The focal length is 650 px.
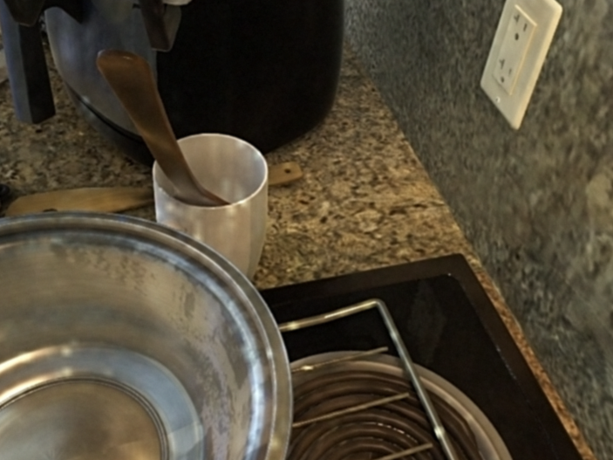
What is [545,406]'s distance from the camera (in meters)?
0.51

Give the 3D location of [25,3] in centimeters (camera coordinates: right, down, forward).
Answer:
(-10.8, -8.8, 25.9)

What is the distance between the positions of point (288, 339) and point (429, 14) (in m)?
0.37

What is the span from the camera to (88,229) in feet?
1.23

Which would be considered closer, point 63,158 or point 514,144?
point 514,144

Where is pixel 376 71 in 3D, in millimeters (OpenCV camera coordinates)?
(91, -205, 826)

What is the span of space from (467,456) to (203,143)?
32.8 centimetres

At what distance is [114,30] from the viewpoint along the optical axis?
0.58 m

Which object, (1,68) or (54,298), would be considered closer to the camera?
(54,298)

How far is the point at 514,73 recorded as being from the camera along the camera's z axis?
0.52 m

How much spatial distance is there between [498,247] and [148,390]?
359 mm

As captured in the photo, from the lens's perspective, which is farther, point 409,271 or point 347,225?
point 347,225

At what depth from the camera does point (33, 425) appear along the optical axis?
361 millimetres

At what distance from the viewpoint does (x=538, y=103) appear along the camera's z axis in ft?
1.66

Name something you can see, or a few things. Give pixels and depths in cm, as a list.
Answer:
- brown spatula [120,65]: 29.2 cm

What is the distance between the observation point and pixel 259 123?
2.198 feet

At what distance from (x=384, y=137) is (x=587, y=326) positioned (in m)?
0.36

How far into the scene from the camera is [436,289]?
591 mm
